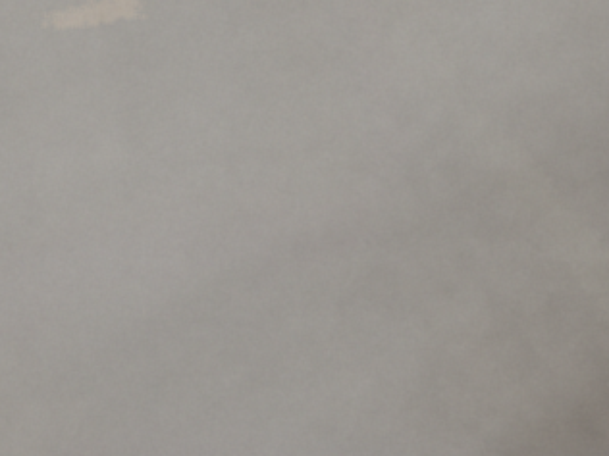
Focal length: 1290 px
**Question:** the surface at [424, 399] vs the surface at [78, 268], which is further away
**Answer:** The surface at [424, 399] is farther.

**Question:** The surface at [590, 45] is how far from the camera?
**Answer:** Looks like 200 mm.

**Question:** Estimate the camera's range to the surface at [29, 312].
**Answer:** I'd estimate 198 mm.

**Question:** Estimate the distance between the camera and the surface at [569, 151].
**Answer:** Estimated at 210 mm.

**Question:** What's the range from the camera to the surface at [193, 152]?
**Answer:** Approximately 191 mm.

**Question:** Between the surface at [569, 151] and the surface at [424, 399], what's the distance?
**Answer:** It comes to 53 mm.

